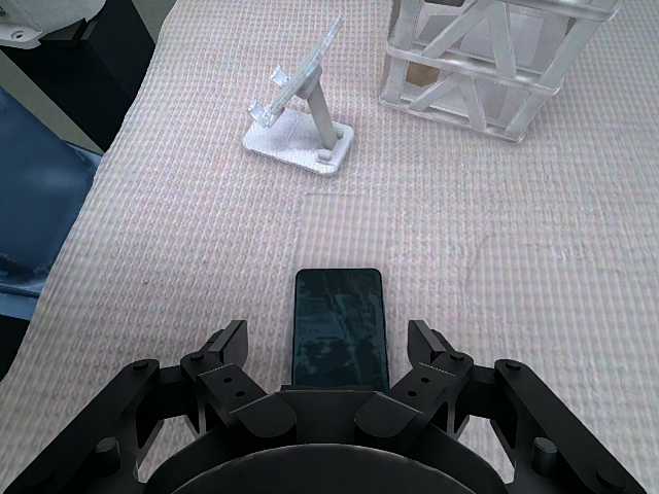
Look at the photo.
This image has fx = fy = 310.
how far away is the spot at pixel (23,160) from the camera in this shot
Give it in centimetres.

40 centimetres.

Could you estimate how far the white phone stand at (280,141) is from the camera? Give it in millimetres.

329 millimetres.

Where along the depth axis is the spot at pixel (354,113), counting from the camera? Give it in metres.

0.35 metres.

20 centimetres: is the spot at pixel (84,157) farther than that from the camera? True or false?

True.

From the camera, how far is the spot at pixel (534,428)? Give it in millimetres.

88 millimetres.

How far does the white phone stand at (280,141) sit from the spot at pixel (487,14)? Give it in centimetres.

21 centimetres.

